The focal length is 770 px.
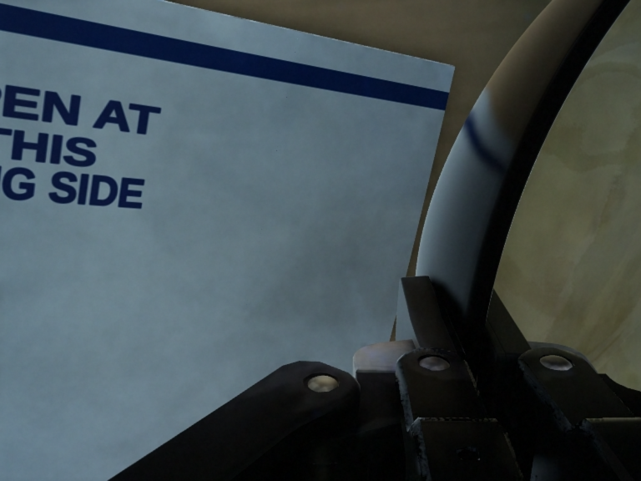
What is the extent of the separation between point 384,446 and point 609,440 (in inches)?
1.33

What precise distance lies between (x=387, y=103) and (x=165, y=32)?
0.078m

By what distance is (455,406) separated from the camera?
0.108 m

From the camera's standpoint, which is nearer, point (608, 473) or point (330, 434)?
point (608, 473)

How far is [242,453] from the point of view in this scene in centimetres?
9.8

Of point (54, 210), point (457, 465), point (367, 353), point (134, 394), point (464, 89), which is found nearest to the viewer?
point (457, 465)

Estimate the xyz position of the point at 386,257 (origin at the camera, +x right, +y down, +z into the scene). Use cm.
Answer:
(2.3, 0.6, 27.1)

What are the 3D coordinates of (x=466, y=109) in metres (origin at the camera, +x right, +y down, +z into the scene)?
(0.053, -0.047, 0.278)

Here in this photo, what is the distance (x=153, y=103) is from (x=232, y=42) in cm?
2.8

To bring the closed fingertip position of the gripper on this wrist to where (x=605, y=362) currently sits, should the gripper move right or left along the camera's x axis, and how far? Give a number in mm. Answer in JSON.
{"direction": "right", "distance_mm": 70}

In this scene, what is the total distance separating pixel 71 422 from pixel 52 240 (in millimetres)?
57

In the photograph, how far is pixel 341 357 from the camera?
0.902 ft

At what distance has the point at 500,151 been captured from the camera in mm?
138

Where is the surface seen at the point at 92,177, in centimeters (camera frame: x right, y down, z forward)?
(-6.1, -1.7, 20.7)

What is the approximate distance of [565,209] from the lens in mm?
222

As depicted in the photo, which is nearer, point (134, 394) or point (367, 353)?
point (367, 353)

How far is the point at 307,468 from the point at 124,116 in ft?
0.407

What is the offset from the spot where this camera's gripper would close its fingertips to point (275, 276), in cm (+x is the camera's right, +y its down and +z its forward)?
(-3.9, -0.6, 8.0)

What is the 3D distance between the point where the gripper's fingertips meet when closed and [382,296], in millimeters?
108

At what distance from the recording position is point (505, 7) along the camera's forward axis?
0.894ft

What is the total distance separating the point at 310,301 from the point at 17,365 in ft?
0.306

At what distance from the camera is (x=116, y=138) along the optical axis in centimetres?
20.7

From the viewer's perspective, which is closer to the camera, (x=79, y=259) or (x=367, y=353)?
(x=367, y=353)

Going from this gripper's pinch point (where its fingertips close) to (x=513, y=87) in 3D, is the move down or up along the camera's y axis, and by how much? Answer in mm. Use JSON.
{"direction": "up", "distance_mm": 46}

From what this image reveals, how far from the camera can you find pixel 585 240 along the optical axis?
0.233 m

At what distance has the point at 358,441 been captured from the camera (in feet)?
0.371

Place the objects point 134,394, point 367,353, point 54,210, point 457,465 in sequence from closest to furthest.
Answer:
point 457,465 → point 367,353 → point 54,210 → point 134,394
